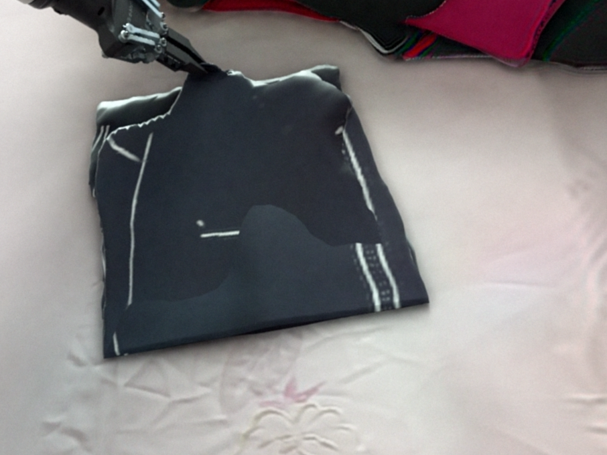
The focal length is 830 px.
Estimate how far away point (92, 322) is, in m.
0.76
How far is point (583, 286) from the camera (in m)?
0.74
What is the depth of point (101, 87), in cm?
95.2
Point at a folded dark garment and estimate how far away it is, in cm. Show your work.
Location: (180, 251)
Edges: (99, 219), (379, 173)
Span in the image = sqrt((379 - 99)^2 + (219 - 173)^2) = 284 px
True span ≈ 27.9 cm
Depth = focal length * true span / span in the image = 830 * 27.9 / 284 = 81.5 cm
